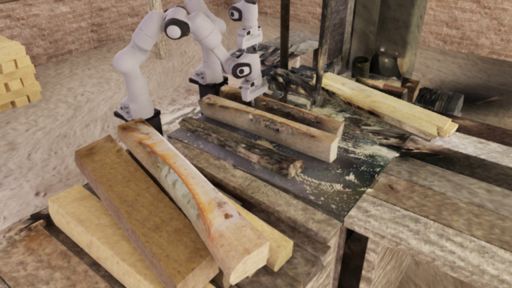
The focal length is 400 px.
Need depth of the bark covered wooden slab near (x=219, y=135) from the camera.
Answer:
I'd estimate 1.98m.
Need depth of the pale wooden plank near (x=303, y=134) from the camera.
Answer:
I'd estimate 1.86m.
Need depth of the weathered wooden boards near (x=323, y=231) from the camera.
Answer:
I'd estimate 1.52m.
